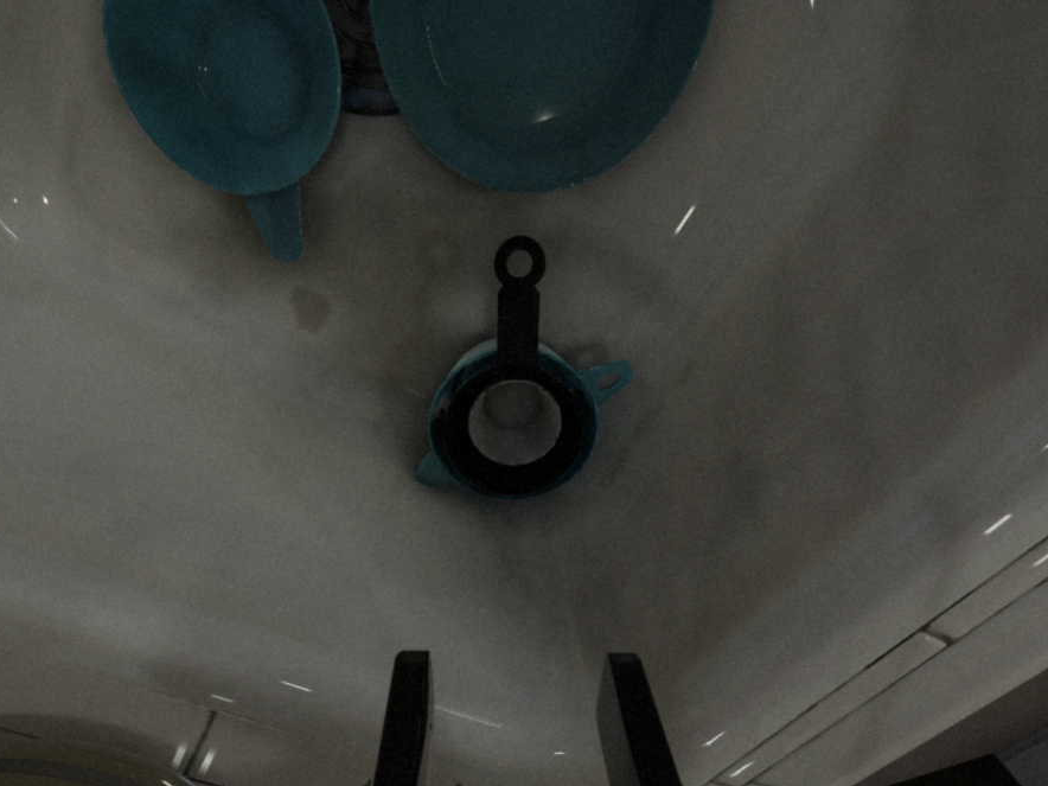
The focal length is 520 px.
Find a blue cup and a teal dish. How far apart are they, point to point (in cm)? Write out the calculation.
Blue cup: pixel (173, 12), depth ≈ 23.8 cm
Teal dish: pixel (485, 31), depth ≈ 25.1 cm
Difference in the image plane ≈ 14.2 cm
Depth difference = 25.1 - 23.8 = 1.3 cm
Distance = √(difference in the image plane² + depth difference²) = √(14.2² + 1.3²) = 14.3 cm
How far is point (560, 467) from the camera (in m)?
0.301
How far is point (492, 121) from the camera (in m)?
0.269
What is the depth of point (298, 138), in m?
0.265
